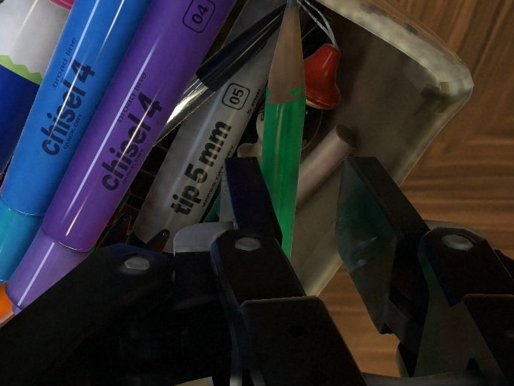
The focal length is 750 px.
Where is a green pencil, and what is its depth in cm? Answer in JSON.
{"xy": [292, 90], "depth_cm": 15.9}
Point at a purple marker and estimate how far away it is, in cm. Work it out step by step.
Pixel: (140, 111)
Edge pixels: (103, 96), (162, 129)
Apparent size = √((162 - 103)² + (129 - 96)²) = 68 px
True size ≈ 1.8 cm
Depth = focal length · true size / apparent size = 750 · 1.8 / 68 = 19.9 cm
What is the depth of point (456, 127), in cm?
28.3
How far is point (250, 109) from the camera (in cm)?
22.1
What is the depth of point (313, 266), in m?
0.193
